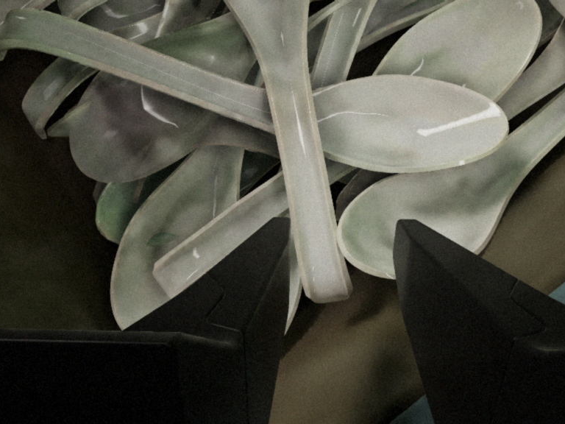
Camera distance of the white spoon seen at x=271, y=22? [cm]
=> 16.7 cm
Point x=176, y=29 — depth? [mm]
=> 189 mm
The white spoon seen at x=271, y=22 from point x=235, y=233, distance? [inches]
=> 2.9 in
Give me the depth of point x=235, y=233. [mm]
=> 168 mm
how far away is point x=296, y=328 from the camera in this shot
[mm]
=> 187 mm
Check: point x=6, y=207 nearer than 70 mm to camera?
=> no
